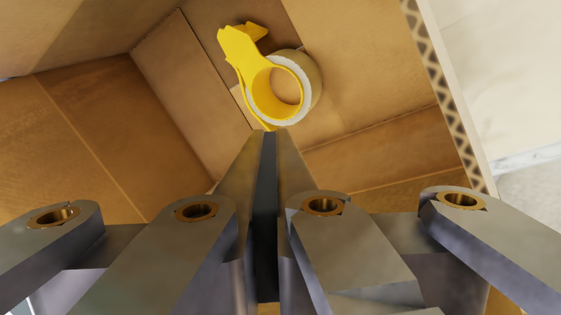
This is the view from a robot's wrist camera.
Question: which one closer to camera, the point at [372, 129] or the point at [230, 98]?
Answer: The point at [372, 129]

Question: What's the depth of the yellow tape dispenser located at [254, 71] in this frame?
Answer: 0.372 m

Question: Work out how far the point at [120, 93] is from the camera's viewpoint.
Answer: 0.474 m

